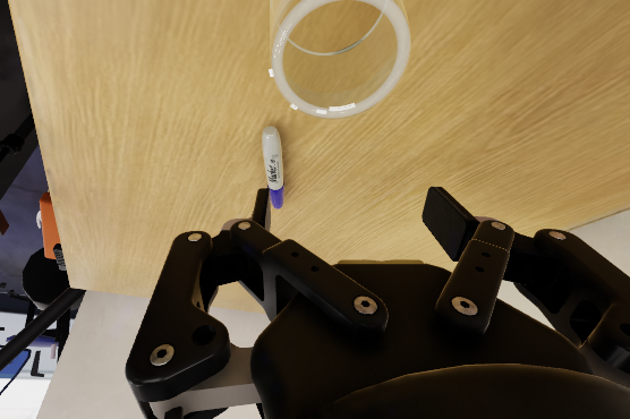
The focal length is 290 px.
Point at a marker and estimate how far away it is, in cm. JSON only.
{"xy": [275, 193], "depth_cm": 35.3}
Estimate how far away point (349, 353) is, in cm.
7.0
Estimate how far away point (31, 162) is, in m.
1.448
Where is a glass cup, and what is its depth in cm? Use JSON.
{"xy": [363, 53], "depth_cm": 14.6}
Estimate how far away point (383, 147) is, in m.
0.321
